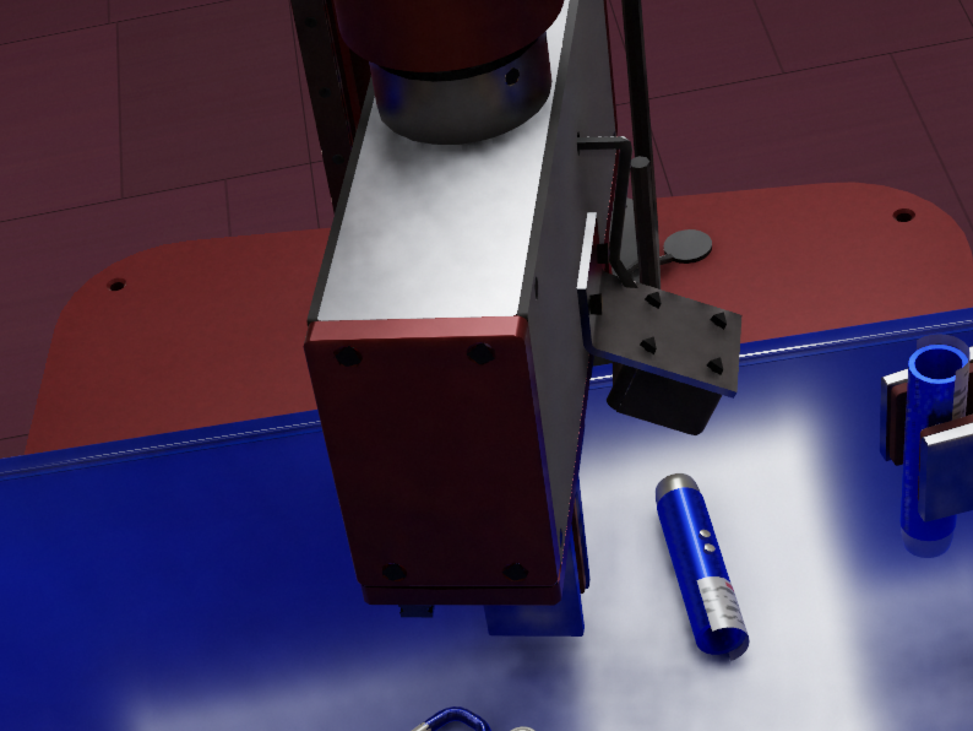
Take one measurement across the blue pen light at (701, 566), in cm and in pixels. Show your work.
Actual span ≈ 1.3 cm
Endpoints: (676, 575), (723, 560)
Span in pixels = √((723 - 676)² + (575 - 560)²) = 49 px
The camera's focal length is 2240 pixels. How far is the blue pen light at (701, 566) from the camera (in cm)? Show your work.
Depth = focal length × actual span / span in pixels = 2240 × 1.3 / 49 = 59.4 cm
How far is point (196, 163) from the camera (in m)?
2.037
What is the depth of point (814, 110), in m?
1.940
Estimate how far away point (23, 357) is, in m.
1.886
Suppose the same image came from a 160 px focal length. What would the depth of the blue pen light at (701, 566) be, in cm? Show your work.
Depth = focal length × actual span / span in pixels = 160 × 1.3 / 49 = 4.2 cm
